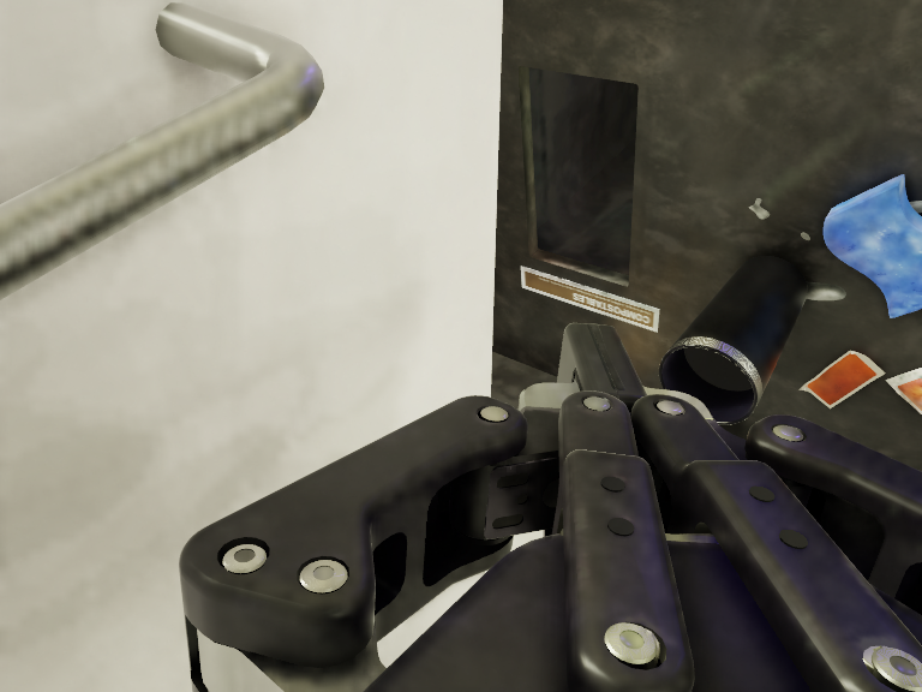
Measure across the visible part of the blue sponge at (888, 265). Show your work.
Real size ≈ 11.5 cm
Edge pixels: (858, 194), (908, 312)
Size in pixels = √((908 − 858)² + (312 − 194)²) = 128 px
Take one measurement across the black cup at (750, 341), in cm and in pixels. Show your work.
Real size ≈ 7.6 cm
Edge pixels: (702, 310), (778, 359)
Size in pixels = √((778 − 702)² + (359 − 310)²) = 90 px
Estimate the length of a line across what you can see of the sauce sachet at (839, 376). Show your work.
Real size ≈ 3.8 cm
Edge pixels: (831, 364), (851, 395)
Size in pixels = √((851 − 831)² + (395 − 364)²) = 37 px
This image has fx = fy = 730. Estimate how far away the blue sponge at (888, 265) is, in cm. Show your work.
Depth = focal length × real size / size in pixels = 730 × 11.5 / 128 = 65.6 cm
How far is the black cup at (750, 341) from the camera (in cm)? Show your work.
Depth = focal length × real size / size in pixels = 730 × 7.6 / 90 = 61.6 cm
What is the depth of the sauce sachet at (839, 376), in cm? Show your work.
Depth = focal length × real size / size in pixels = 730 × 3.8 / 37 = 75.0 cm
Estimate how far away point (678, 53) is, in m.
0.641
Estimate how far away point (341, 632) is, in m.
0.080
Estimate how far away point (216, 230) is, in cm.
13.8
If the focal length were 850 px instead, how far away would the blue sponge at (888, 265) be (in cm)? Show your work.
Depth = focal length × real size / size in pixels = 850 × 11.5 / 128 = 76.4 cm
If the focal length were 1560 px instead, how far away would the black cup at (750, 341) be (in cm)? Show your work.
Depth = focal length × real size / size in pixels = 1560 × 7.6 / 90 = 131.7 cm
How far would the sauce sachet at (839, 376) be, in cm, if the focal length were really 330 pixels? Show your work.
Depth = focal length × real size / size in pixels = 330 × 3.8 / 37 = 33.9 cm
